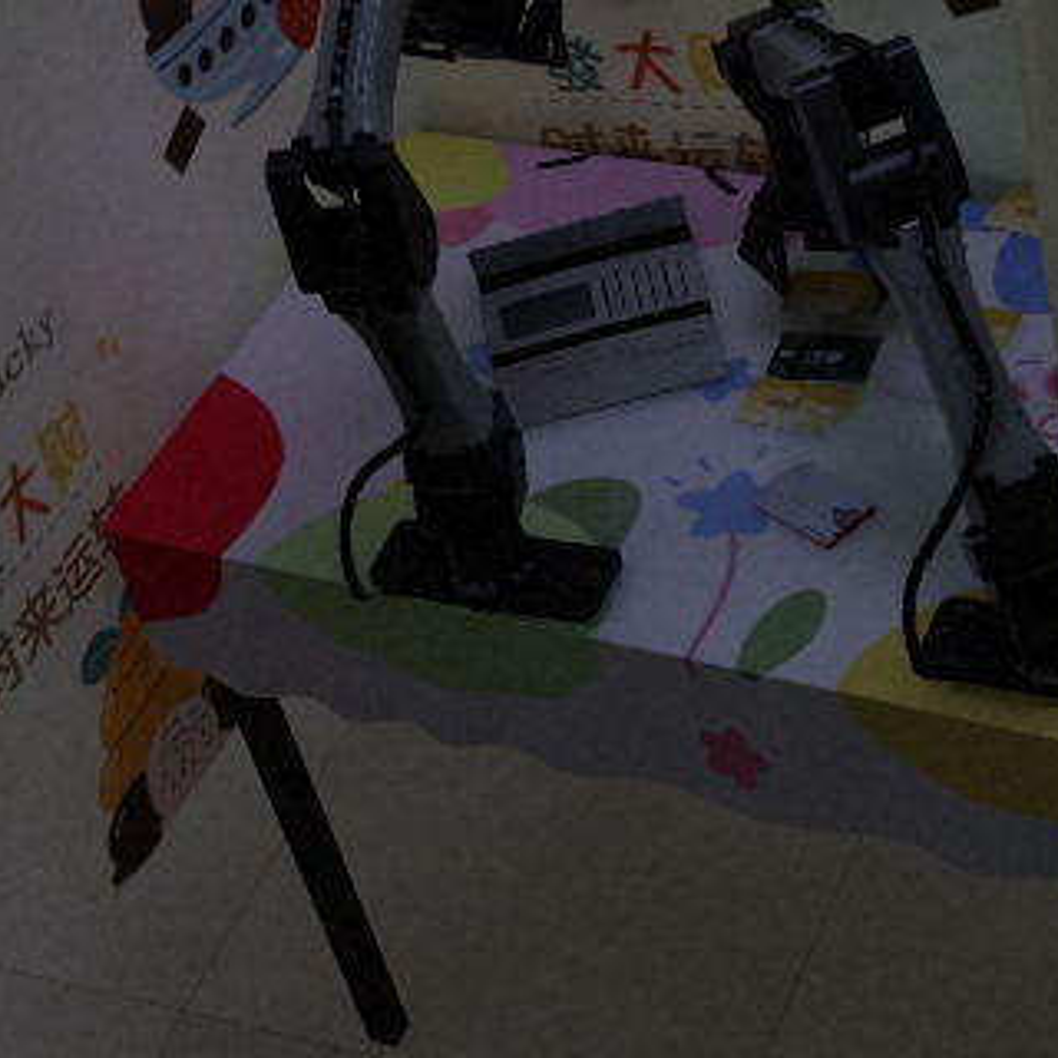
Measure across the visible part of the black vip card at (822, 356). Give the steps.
Physical size ~ 8.4 cm
Endpoints: (773, 353), (874, 360)
Apparent size = sqrt((874 - 773)**2 + (360 - 353)**2) = 101 px
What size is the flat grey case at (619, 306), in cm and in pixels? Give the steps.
Physical size ~ 19.3 cm
Endpoints: (486, 341), (706, 284)
Apparent size = sqrt((706 - 486)**2 + (341 - 284)**2) = 227 px
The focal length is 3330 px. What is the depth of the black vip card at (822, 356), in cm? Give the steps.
Depth = focal length * physical size / apparent size = 3330 * 8.4 / 101 = 277.0 cm
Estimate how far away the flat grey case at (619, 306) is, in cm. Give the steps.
Depth = focal length * physical size / apparent size = 3330 * 19.3 / 227 = 283.1 cm
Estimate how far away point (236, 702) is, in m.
2.976
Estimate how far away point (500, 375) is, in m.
2.817
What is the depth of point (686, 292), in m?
2.828
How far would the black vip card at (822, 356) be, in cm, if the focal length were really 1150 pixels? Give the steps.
Depth = focal length * physical size / apparent size = 1150 * 8.4 / 101 = 95.6 cm
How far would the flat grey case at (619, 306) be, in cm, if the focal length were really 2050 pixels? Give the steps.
Depth = focal length * physical size / apparent size = 2050 * 19.3 / 227 = 174.3 cm
